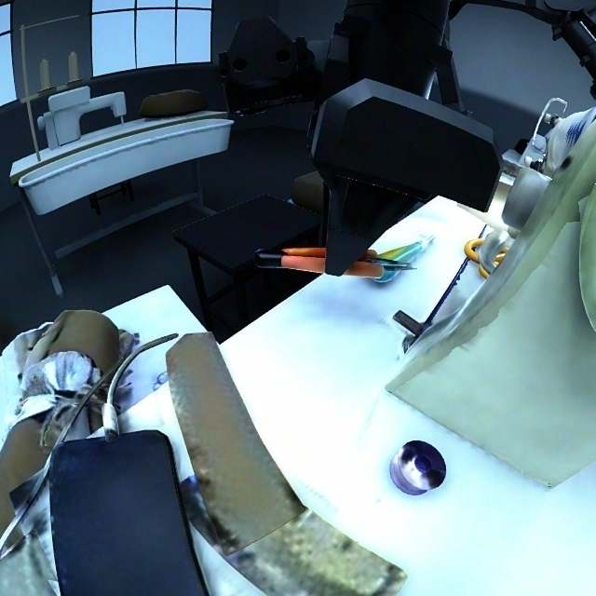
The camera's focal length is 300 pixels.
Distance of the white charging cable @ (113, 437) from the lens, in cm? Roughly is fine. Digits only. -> 13
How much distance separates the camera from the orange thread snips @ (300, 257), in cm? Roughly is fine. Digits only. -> 19
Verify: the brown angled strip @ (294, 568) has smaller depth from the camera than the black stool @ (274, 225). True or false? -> true
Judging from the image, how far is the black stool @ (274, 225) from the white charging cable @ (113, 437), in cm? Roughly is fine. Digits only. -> 83
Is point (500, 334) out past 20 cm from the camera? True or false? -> false
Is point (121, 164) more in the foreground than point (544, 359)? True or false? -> false
